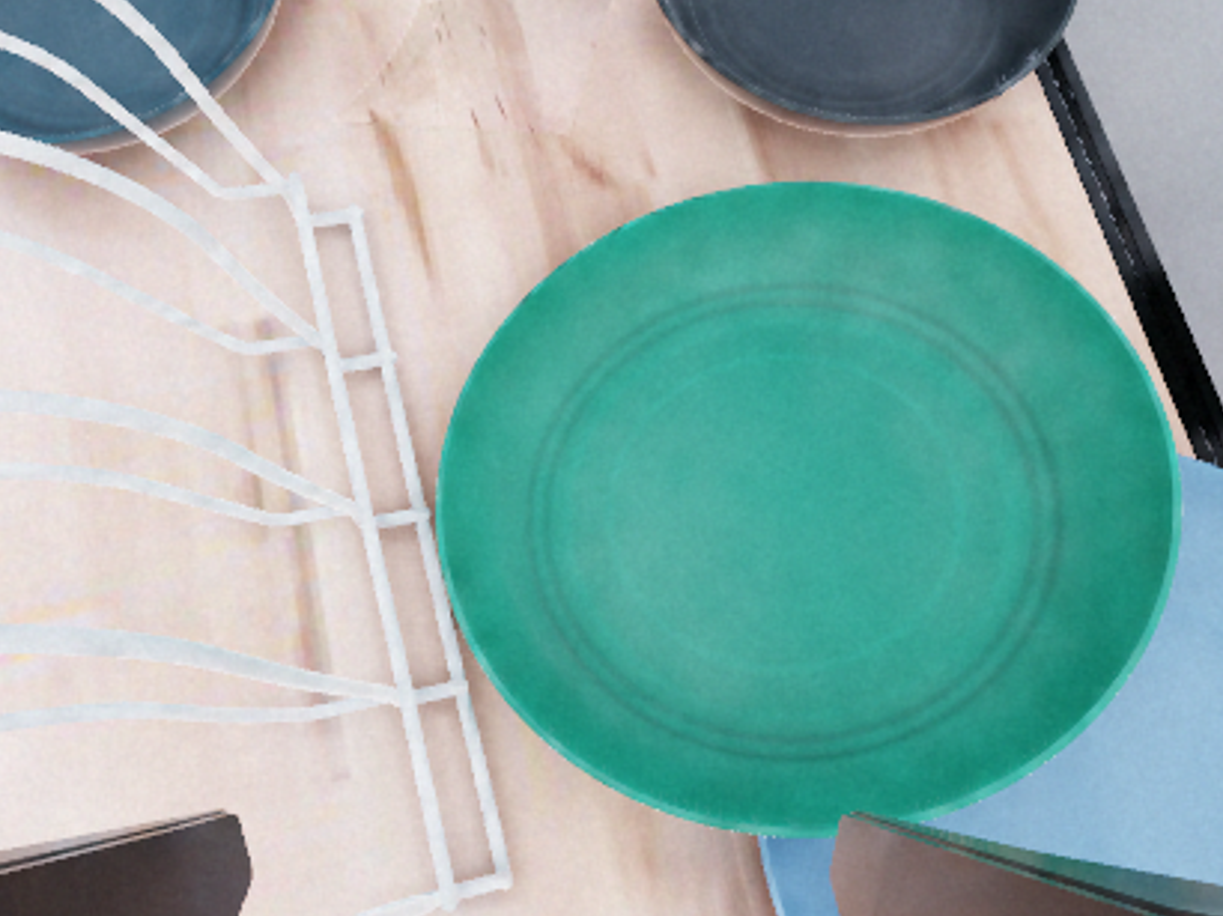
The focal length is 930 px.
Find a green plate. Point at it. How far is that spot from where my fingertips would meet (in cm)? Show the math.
Where the fingertips would meet: pixel (540, 840), depth ≈ 11.6 cm
Green plate: pixel (824, 493), depth ≈ 35.0 cm
Forward = object depth − fingertip depth = 35.0 − 11.6 = 23.4 cm
Right of the fingertips ≈ 9.7 cm
Down from the fingertips ≈ -5.4 cm
Total distance = √(forward² + right² + down²) = √(23.4² + 9.7² + (-5.4)²) = 25.9 cm
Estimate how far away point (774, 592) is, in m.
0.339
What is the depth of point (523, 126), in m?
0.420
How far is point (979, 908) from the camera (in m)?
0.076
